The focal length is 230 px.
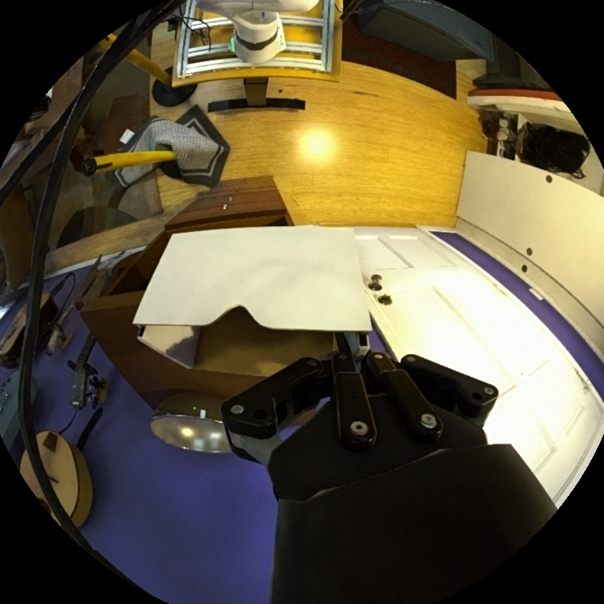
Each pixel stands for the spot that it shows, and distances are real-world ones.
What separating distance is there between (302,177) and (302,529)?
173.3 centimetres

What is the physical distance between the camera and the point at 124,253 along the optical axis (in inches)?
48.12

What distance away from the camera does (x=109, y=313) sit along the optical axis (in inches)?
9.24

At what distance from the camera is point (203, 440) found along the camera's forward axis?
39.6 centimetres

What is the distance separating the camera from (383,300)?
89.9 centimetres

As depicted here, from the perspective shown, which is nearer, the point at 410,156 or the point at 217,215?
the point at 217,215

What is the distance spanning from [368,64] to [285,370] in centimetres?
201.5

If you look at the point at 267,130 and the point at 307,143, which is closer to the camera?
the point at 267,130

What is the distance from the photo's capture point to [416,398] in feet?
0.246

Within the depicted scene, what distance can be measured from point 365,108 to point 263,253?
5.940ft

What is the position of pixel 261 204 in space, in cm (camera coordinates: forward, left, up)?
(62.8, 12.1, 28.9)

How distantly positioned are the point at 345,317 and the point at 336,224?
1.752 m

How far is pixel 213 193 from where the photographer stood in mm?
917

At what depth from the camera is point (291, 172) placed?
144.6 centimetres

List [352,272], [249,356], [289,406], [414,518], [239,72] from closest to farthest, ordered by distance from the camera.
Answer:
[414,518]
[289,406]
[352,272]
[249,356]
[239,72]

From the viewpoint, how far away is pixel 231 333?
7.81 inches

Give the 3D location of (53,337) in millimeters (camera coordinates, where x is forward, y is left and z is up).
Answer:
(576, 1128, -163)
